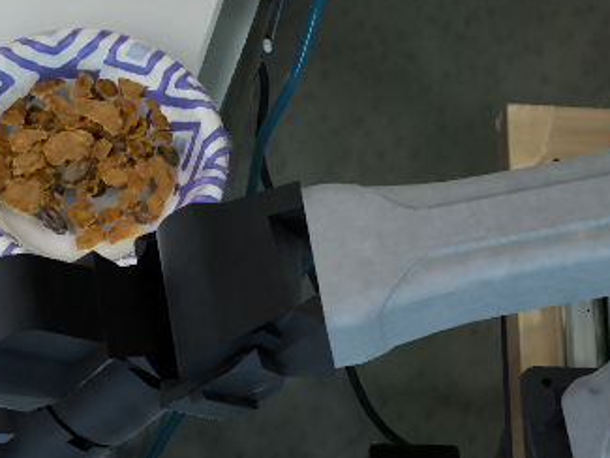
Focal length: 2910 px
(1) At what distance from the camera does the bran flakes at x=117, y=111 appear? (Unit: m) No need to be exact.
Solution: 1.6 meters
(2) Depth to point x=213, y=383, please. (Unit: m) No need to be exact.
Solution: 1.2 meters
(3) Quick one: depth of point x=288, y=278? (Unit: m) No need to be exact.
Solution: 1.2 meters
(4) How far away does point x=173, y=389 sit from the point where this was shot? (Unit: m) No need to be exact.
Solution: 1.2 meters
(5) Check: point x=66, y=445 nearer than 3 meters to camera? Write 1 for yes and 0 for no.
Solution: 1
